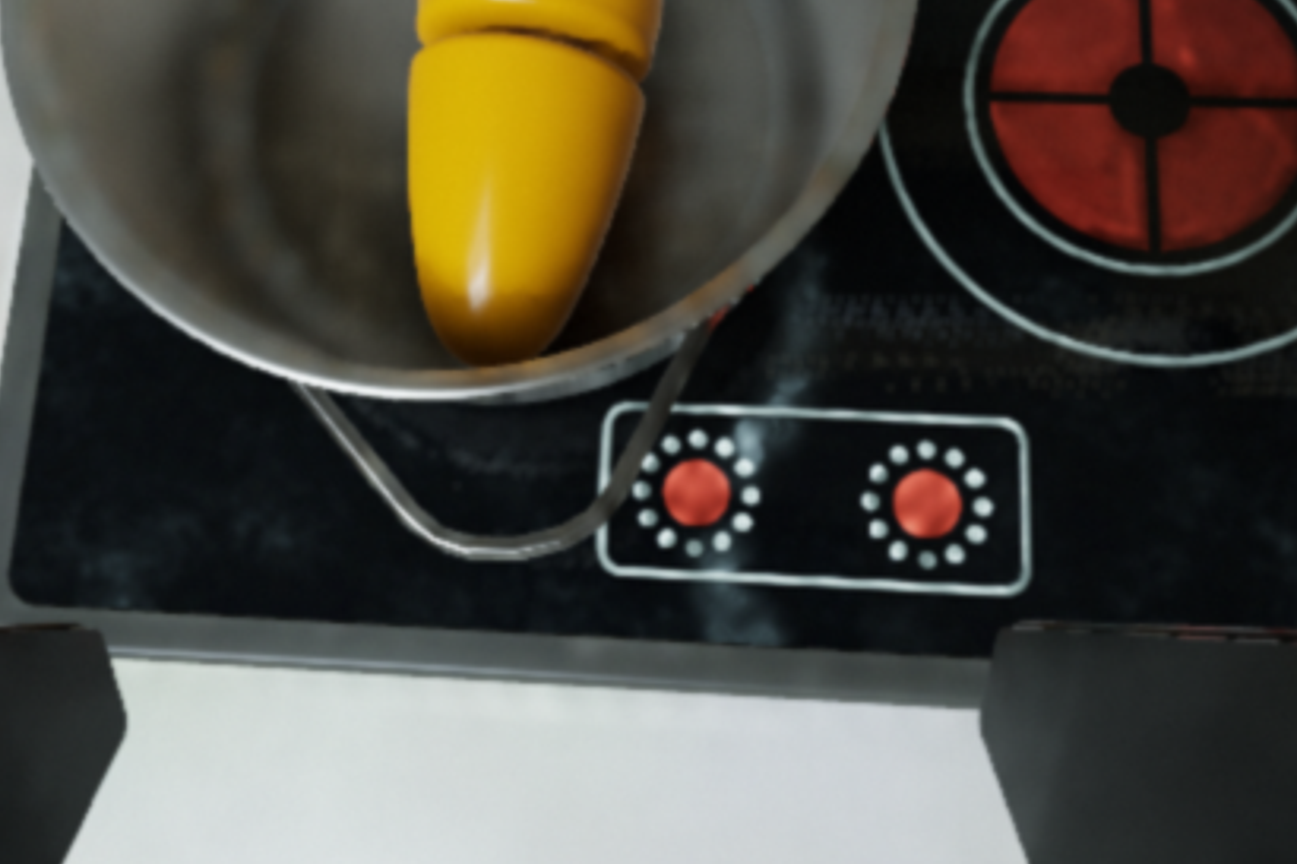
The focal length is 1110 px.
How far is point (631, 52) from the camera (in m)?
0.167
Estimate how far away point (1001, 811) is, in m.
0.173
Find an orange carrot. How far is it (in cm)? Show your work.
Location: (510, 23)
Endpoints: (417, 53), (644, 77)
Apparent size = √((644 − 417)² + (77 − 53)²) = 228 px
True size ≈ 3.6 cm
Distance = focal length × true size ÷ apparent size = 1110 × 3.6 ÷ 228 = 17.5 cm
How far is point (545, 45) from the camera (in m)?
0.156
